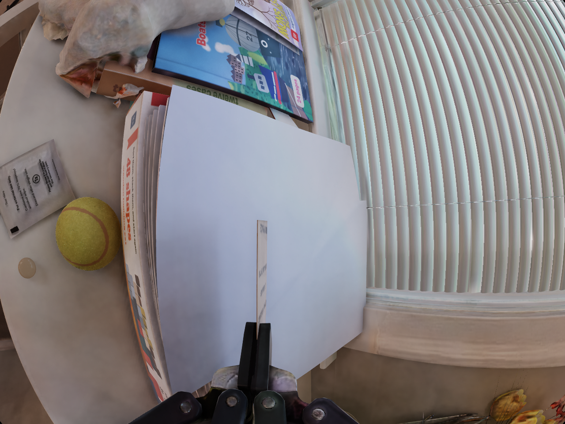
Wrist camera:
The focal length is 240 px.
How far above or below the gripper's pointing line is the blue picture book at (205, 47) in the wrist camera image? [mm]
up by 178 mm

What direction, left or right, puts the gripper in line with the glossy beige disc?
left

Determine whether the yellow tennis ball is within 100 mm of the end-effector fingertips. Answer yes or no.
no

